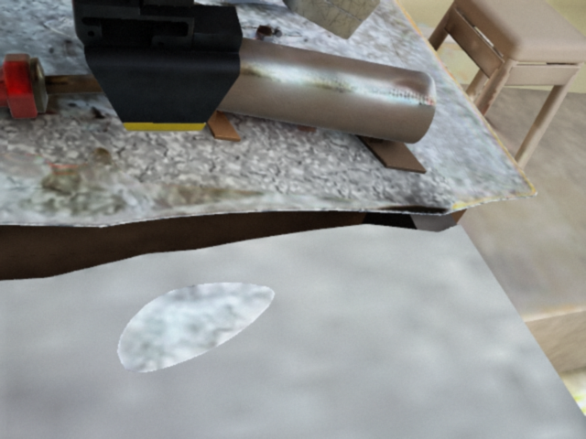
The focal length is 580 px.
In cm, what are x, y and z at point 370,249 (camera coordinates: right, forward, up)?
(4.2, 31.2, -1.6)

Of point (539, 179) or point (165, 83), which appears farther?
point (539, 179)

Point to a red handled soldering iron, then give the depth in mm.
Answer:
[24,95], 280 mm

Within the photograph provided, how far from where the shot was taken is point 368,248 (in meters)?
0.31

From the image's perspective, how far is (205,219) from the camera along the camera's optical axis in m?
0.35

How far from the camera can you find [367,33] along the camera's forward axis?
47.1 centimetres

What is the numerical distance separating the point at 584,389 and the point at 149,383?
6.468ft

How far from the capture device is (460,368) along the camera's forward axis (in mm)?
275

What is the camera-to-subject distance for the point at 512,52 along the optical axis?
133.5 centimetres

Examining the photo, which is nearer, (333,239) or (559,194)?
(333,239)

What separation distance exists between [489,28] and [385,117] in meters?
1.20

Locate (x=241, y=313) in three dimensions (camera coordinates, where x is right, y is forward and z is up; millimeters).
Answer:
(-24, 266, -43)

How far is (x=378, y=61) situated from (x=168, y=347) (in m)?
0.29

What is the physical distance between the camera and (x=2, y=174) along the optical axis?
0.895 ft

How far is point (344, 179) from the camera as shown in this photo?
33.9 cm

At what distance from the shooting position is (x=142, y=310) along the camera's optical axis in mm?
254

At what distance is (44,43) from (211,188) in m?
0.15

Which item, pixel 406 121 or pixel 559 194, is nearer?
pixel 406 121

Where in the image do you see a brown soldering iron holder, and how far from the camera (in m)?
(385, 119), 0.332 m
